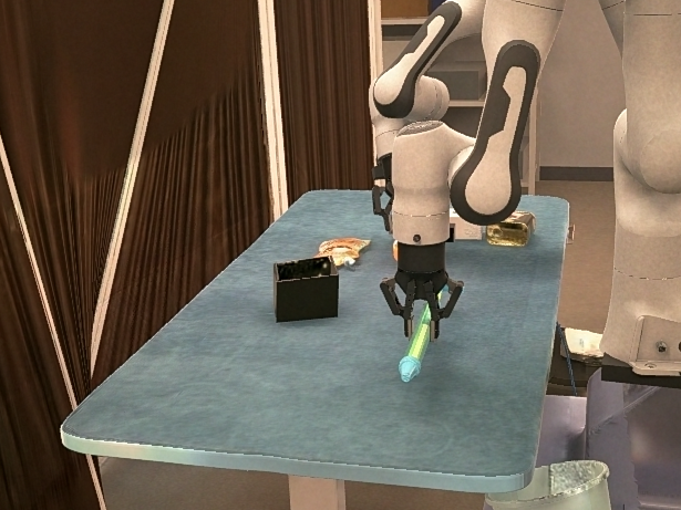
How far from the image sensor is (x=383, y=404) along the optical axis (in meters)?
1.46

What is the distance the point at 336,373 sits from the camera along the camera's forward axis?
1.56 metres

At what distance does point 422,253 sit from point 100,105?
3.101 ft

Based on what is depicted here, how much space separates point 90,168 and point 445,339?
0.92 m

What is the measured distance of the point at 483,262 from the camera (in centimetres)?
203.4

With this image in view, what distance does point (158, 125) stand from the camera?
234.9cm

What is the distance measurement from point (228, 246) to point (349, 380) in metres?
1.23

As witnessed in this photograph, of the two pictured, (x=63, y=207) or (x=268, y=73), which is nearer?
(x=63, y=207)

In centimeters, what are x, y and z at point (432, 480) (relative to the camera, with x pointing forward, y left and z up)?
(127.5, -12.1, -29.8)

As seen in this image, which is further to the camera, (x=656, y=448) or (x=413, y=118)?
(x=413, y=118)

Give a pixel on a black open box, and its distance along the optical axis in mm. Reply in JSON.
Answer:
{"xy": [307, 293], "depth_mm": 1760}

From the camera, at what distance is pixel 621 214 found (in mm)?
1472

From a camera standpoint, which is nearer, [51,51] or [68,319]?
[51,51]

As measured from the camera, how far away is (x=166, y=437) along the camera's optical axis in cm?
138.9

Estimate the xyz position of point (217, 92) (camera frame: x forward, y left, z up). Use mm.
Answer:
(2484, 316, 418)

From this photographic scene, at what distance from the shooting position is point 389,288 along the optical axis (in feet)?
5.04

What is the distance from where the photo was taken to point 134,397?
151.3cm

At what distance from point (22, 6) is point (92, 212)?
1.662 feet
